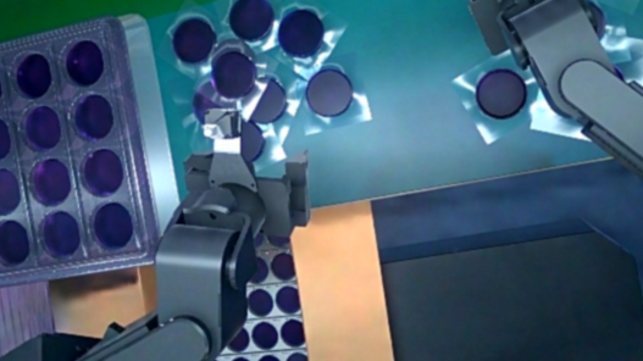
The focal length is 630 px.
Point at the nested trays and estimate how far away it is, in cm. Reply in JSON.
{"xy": [154, 106], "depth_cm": 85.0}
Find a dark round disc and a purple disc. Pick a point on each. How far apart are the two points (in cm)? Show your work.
Dark round disc: at (343, 103), depth ≈ 80.3 cm
Purple disc: at (10, 196), depth ≈ 87.3 cm
Offset in the image plane ≈ 47.9 cm
Depth offset = 87.3 - 80.3 = 7.0 cm
Straight-line distance = √(offset in the image plane² + depth offset²) = √(47.9² + 7.0²) = 48.4 cm
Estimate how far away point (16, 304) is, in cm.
139.7
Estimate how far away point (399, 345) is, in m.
1.321
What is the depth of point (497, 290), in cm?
127.4
